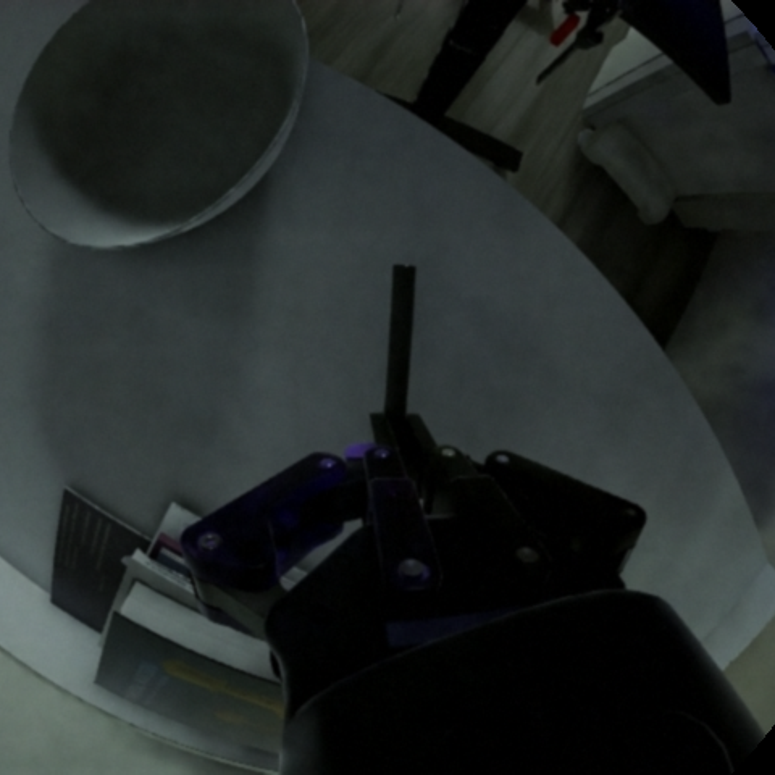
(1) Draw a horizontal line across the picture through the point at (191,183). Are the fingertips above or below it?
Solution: below
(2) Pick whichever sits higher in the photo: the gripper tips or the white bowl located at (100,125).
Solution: the white bowl located at (100,125)
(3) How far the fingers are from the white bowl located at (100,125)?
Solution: 0.262 m
